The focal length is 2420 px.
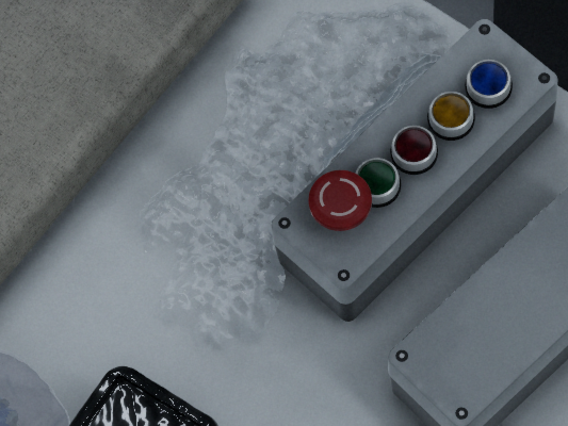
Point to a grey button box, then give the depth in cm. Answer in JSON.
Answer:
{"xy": [389, 176], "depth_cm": 156.3}

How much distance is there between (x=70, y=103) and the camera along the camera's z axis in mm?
1634

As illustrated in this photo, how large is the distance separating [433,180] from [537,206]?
0.315 ft

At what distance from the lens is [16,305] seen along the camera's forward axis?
1.630 metres

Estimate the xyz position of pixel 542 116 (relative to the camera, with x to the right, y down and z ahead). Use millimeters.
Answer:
(174, -65, 1621)

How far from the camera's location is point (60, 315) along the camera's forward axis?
63.98 inches

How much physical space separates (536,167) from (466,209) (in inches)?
2.23

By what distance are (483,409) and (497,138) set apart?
0.611ft

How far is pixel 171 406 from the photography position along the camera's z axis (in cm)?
152.9

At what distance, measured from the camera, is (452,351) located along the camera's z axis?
152.6 cm

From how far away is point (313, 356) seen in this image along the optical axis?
160.1 cm

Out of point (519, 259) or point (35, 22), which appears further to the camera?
point (35, 22)

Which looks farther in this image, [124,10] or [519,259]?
[124,10]

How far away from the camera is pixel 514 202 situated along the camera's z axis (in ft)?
5.360

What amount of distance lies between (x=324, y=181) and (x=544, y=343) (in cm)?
17.4

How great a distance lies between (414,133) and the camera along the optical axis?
1.573 m

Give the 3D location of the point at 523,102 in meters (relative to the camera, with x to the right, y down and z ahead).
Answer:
(0.158, -0.073, 1.590)
